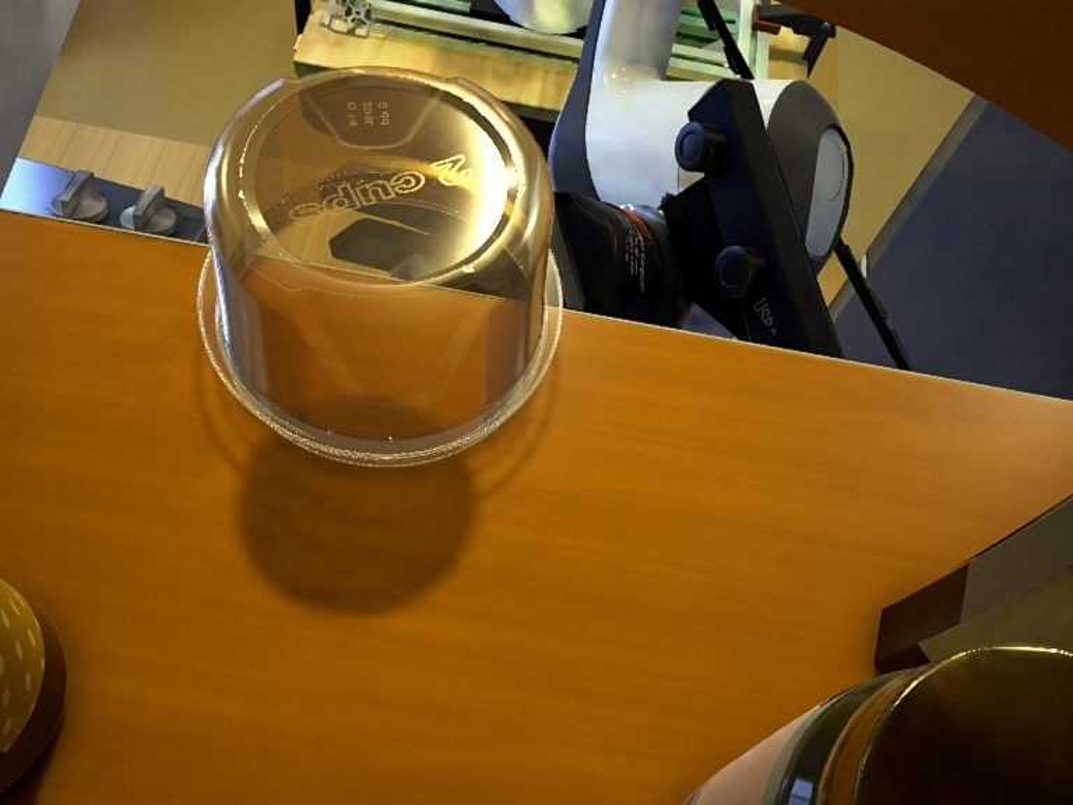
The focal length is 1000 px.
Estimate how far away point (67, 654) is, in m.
0.28
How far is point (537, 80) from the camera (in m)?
1.17
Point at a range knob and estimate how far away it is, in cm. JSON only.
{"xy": [78, 207], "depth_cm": 96.6}
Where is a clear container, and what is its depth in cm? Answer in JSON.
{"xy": [345, 313], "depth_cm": 25.8}
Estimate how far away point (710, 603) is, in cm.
31.0
